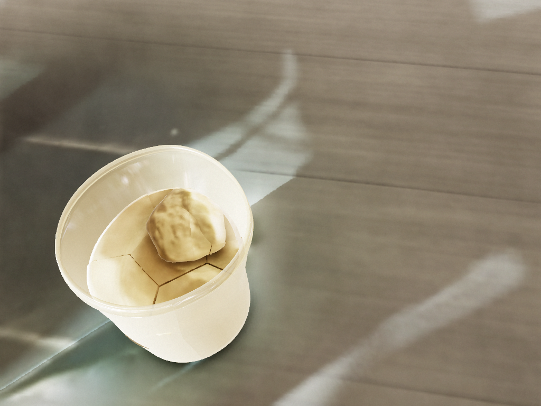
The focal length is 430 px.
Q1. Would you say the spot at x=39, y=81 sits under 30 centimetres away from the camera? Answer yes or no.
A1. no

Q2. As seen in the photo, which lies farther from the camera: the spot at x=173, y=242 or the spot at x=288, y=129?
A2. The spot at x=288, y=129 is further.

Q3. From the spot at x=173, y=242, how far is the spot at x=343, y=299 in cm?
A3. Straight line: 18.2 centimetres.

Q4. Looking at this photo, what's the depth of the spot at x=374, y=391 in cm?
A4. That's 34.5 centimetres.

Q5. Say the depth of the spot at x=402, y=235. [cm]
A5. Its depth is about 41.8 centimetres.

